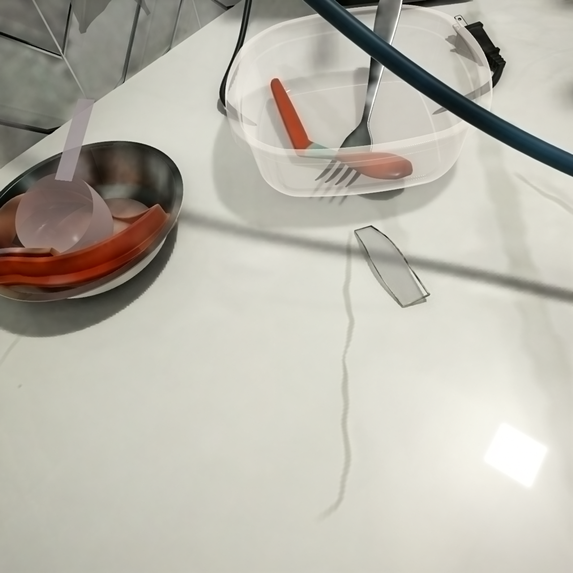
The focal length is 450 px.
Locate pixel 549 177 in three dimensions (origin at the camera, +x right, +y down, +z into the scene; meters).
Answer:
(0.167, -0.069, 0.284)

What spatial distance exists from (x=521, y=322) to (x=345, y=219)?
11.8 centimetres

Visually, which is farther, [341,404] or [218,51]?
[218,51]

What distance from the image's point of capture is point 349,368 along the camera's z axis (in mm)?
228

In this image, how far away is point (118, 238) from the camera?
257 mm

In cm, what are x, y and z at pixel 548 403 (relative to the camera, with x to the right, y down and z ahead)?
(12.0, 5.4, 20.5)

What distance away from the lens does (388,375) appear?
0.223 m

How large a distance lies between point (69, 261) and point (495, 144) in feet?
0.932

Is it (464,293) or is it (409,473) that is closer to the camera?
(409,473)

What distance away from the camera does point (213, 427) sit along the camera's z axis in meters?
0.220

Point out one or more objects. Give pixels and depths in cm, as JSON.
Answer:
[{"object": "steel fork", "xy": [377, 71], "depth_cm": 32.5}, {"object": "red utensil", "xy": [298, 129], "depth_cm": 32.7}, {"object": "frosted scoop", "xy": [74, 201], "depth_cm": 29.7}]

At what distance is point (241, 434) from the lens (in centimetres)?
21.6

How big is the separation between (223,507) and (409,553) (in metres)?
0.080

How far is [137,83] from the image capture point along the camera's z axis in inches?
16.54

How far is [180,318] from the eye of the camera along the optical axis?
10.23 inches

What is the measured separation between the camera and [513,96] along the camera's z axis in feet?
1.097

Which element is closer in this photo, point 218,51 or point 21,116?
point 21,116

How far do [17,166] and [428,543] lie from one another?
39.2 cm
